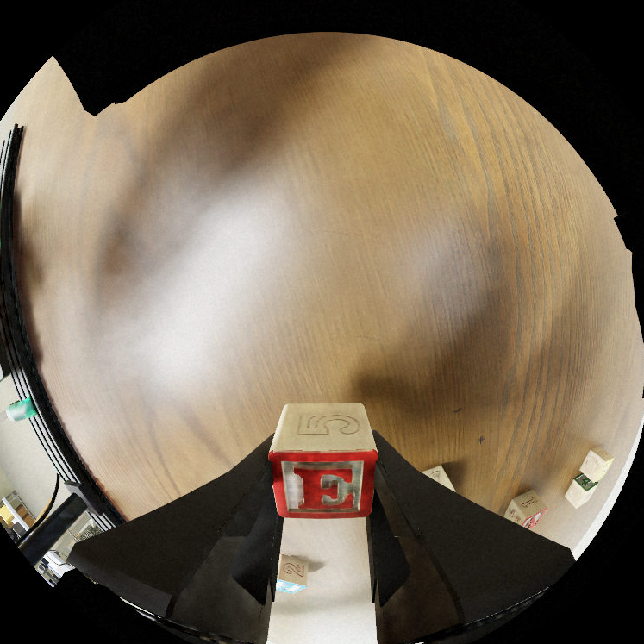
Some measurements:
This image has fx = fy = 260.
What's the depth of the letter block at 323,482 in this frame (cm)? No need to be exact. 7
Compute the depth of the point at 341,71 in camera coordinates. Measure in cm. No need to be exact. 10
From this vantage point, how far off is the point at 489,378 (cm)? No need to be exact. 14
